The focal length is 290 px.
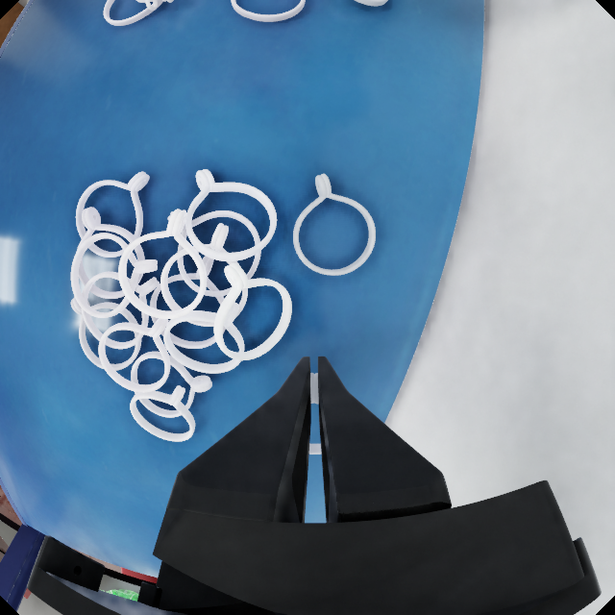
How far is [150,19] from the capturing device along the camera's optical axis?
0.101 m

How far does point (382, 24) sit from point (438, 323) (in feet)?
0.678

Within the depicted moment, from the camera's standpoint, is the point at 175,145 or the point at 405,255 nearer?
the point at 175,145

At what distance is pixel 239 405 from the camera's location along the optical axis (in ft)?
0.573

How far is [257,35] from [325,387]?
0.192m

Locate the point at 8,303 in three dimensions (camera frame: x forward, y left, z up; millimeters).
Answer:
(133, 221, 3)

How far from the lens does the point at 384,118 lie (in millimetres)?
141

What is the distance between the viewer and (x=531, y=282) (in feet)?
0.346

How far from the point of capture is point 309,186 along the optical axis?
0.482 ft

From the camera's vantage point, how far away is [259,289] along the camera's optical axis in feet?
0.517

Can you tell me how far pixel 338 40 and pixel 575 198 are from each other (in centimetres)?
15.7

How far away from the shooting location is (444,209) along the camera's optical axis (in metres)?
0.160

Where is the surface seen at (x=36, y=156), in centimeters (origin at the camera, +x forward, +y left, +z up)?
(11.3, 18.0, 10.0)

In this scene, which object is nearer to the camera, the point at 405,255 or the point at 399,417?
the point at 405,255

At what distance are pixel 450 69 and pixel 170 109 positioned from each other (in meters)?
0.183

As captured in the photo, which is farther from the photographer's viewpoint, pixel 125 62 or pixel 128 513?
pixel 128 513

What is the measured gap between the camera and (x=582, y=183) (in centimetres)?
7.7
